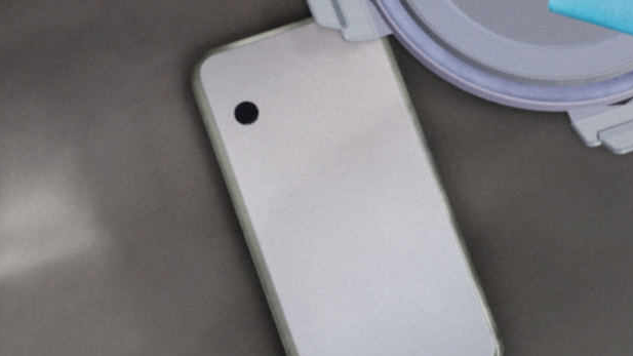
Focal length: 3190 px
Input: Is the phone at (380, 290) more distant from the camera than 21 inches?
Output: yes
Input: Is point (283, 149) more distant from the camera than 100 inches?
Output: no
Input: Is point (88, 339) more distant from the camera than 99 inches?
Output: no
Input: Is point (605, 319) more distant from the camera than 70 inches?
Output: no
Input: Is point (118, 95) more distant from the camera than 30 inches?
Output: yes
Input: Is point (569, 164) more distant from the camera than 60 inches?
Output: no
Input: What's the straight distance from point (283, 149) over to the phone at (380, 290)?
Output: 2.5 inches
